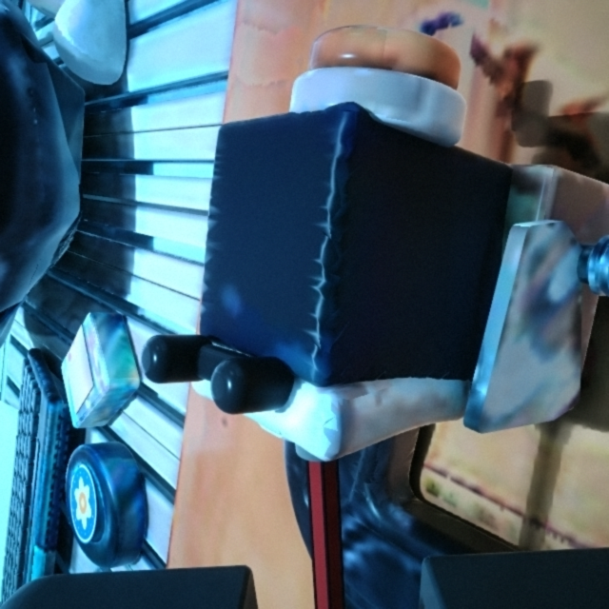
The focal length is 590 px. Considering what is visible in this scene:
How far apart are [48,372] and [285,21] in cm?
34.4

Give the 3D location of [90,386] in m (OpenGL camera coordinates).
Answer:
(-0.133, -0.051, -0.369)

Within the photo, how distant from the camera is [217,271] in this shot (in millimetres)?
125

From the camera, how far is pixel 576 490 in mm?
152

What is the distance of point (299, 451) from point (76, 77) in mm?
462

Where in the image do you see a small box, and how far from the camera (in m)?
(101, 341), 0.367 m

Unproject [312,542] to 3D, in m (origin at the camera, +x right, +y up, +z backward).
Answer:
(0.002, -0.049, -0.122)

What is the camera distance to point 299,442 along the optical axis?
0.335ft

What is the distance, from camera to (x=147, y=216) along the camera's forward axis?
36.8cm

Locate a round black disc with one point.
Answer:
(110,467)

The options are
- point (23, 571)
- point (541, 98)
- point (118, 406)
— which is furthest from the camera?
point (23, 571)

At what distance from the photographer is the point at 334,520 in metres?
0.121

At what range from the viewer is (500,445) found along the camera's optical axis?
169mm

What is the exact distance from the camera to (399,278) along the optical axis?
0.366ft

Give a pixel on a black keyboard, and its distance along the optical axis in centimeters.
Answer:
(50, 442), 42.8 centimeters

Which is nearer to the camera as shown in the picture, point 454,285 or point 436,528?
point 454,285

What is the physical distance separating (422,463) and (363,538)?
0.098 feet

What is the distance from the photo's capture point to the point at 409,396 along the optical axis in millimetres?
112

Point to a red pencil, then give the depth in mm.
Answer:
(327, 595), 124 mm

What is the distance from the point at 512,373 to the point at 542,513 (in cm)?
6.0
